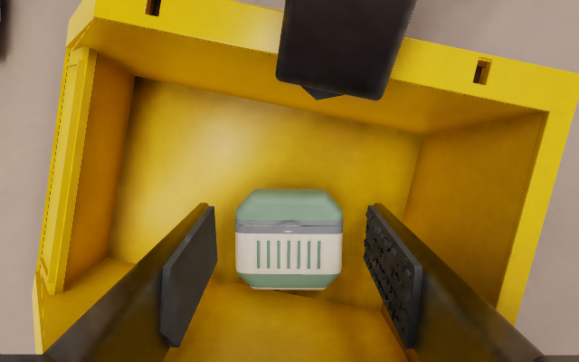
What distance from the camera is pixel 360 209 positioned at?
15.5 centimetres

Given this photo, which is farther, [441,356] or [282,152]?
[282,152]

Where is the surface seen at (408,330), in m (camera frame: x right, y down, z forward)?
(0.031, 0.039, 0.084)

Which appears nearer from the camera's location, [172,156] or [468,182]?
[468,182]

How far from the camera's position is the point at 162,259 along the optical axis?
8.3cm

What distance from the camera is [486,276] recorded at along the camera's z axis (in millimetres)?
92

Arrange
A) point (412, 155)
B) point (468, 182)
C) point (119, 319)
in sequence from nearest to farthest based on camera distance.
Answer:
point (119, 319) < point (468, 182) < point (412, 155)

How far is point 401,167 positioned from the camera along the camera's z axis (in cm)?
15.3

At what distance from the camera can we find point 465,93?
0.081 metres

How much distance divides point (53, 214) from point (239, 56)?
99 millimetres

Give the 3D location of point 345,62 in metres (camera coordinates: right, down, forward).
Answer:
(0.013, -0.027, 0.072)

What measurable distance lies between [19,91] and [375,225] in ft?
0.581

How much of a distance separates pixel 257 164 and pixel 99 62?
0.244 feet

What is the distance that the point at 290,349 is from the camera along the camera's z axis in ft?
0.384

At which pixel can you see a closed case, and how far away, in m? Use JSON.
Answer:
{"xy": [271, 224], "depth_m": 0.134}

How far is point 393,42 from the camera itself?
0.226 ft

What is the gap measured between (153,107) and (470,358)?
5.91 inches

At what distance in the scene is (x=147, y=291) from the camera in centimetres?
7.2
